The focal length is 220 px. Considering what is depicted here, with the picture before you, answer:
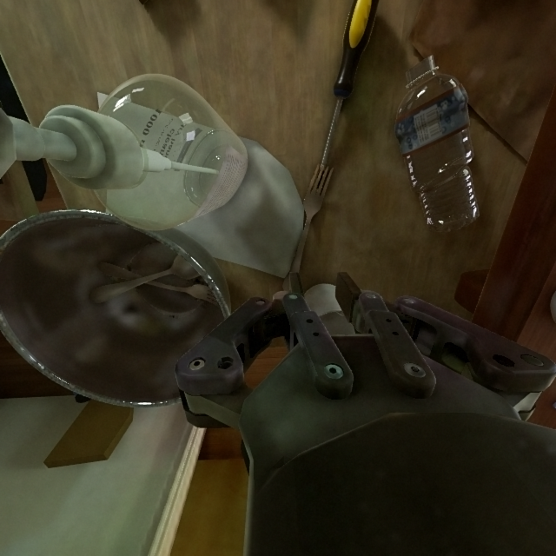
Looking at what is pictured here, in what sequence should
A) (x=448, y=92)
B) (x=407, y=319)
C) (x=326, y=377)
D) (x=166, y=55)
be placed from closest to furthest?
(x=326, y=377) < (x=407, y=319) < (x=448, y=92) < (x=166, y=55)

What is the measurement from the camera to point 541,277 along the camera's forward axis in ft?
0.630

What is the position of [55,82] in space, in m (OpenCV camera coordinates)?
(-0.267, -0.233, 0.261)

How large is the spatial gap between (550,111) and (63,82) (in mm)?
488

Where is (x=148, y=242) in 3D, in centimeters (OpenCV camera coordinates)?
(-19.9, -5.4, 33.5)

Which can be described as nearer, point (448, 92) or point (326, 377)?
point (326, 377)

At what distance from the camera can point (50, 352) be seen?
27.7 centimetres

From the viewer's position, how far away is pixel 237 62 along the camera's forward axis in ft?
0.832

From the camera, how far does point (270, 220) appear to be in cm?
32.5

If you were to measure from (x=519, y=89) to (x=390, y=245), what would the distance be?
223 mm

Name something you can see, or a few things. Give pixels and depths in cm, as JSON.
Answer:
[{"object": "metal fork", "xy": [199, 288], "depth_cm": 33.6}, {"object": "clear soap pump bottle", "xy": [187, 131], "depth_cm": 12.0}, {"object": "screwdriver", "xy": [365, 21], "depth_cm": 21.8}, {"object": "spoon", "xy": [182, 268], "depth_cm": 33.1}]

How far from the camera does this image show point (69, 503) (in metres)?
1.162

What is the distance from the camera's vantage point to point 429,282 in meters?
0.367

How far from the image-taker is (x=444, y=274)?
1.186 ft

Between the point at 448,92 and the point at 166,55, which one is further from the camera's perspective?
the point at 166,55

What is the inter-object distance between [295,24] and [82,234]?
347 mm

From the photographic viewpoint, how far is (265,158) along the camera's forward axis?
0.957 ft

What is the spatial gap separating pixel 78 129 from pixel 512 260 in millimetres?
320
